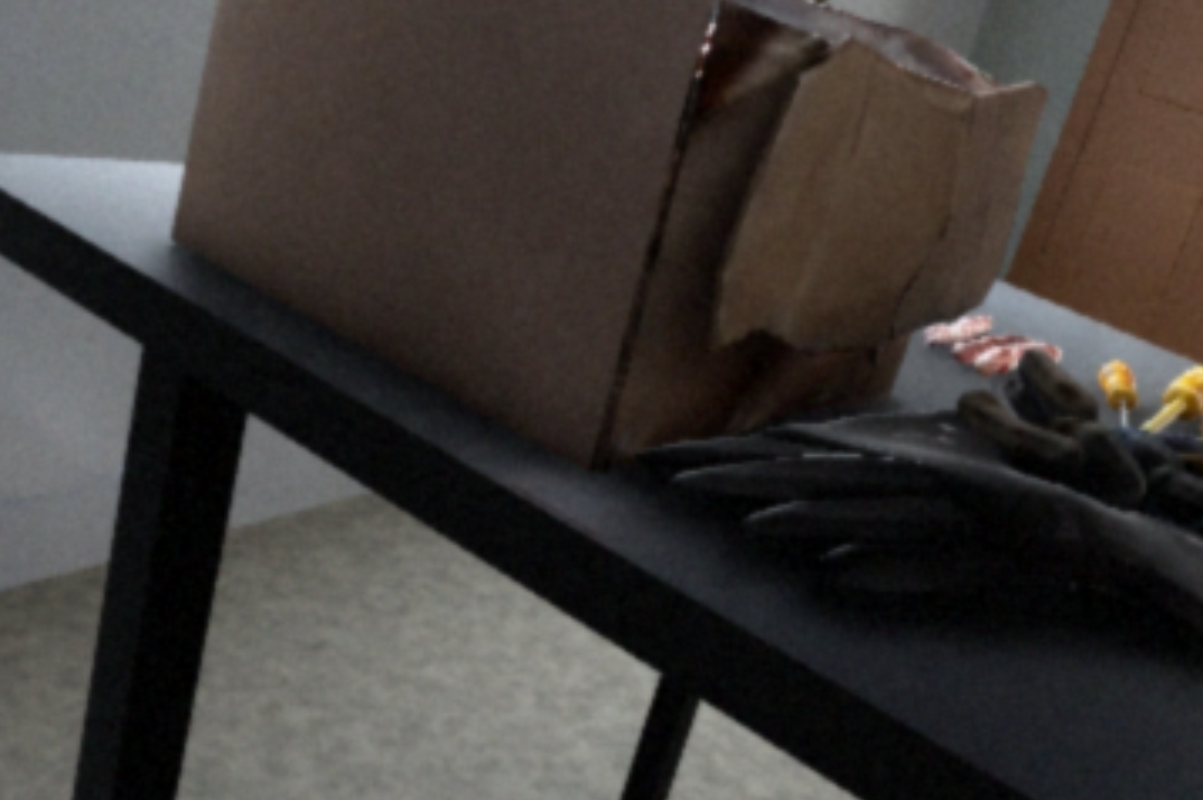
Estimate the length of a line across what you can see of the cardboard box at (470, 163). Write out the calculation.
True span: about 35.5 cm
Edge pixels: (202, 84), (970, 311)
Apparent span = sqrt((970 - 202)^2 + (311 - 84)^2) = 801 px
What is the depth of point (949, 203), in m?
0.513
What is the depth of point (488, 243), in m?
0.437
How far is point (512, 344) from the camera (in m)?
0.441
